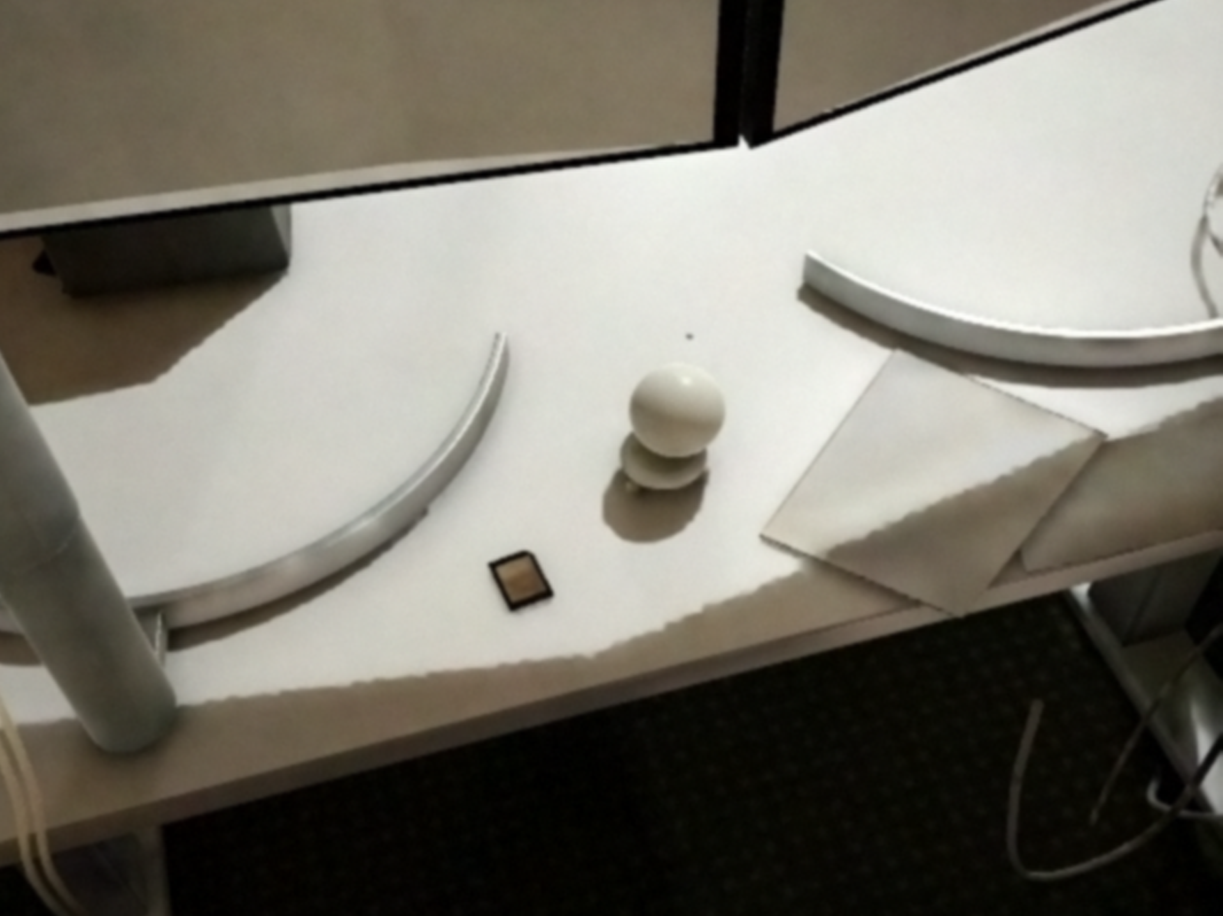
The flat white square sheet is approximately 4.5 in in width.
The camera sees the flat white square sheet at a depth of 26.7 in.
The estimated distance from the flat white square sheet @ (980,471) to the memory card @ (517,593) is 9.7 in.
